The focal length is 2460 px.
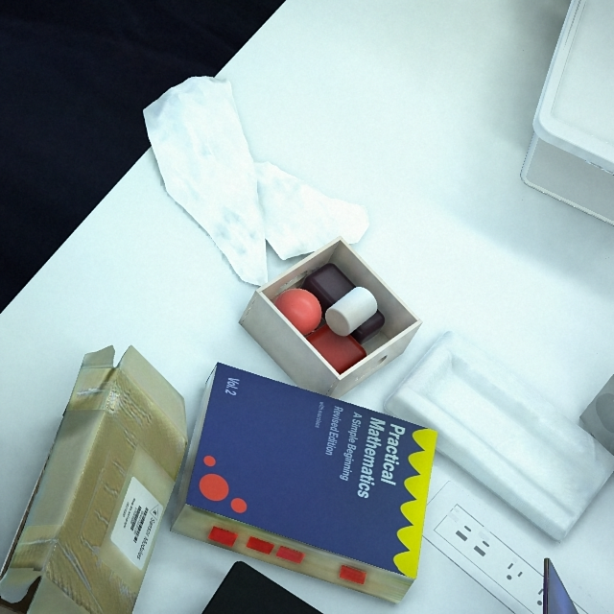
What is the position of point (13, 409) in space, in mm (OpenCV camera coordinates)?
(-289, 101, 2429)

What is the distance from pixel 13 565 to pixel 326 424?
400mm

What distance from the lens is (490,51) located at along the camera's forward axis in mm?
2911

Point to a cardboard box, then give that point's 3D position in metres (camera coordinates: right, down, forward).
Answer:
(143,446), at (-0.157, 0.134, 2.358)

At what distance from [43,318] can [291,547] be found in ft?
1.153

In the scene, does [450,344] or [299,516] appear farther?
[450,344]

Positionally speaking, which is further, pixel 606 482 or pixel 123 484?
pixel 606 482

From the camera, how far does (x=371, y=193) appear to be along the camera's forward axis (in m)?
2.731

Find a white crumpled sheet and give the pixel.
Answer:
(223,190)

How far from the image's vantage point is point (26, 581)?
86.88 inches

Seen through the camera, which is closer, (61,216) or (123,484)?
(123,484)

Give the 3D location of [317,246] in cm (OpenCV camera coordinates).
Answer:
(1.1, -6.5, 264.4)

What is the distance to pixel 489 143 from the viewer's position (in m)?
2.829

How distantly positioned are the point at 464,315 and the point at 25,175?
1062mm

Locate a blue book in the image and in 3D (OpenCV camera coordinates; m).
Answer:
(269, 507), at (-0.037, 0.195, 2.401)

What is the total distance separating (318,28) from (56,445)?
739 millimetres

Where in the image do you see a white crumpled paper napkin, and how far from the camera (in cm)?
(302, 220), 264.9 cm

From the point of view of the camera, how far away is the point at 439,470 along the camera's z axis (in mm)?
2552

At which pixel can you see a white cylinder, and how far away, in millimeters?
(337,318), 2542 millimeters

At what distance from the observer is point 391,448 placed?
8.167 ft

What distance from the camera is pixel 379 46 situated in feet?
9.377

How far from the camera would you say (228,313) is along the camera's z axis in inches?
101.47
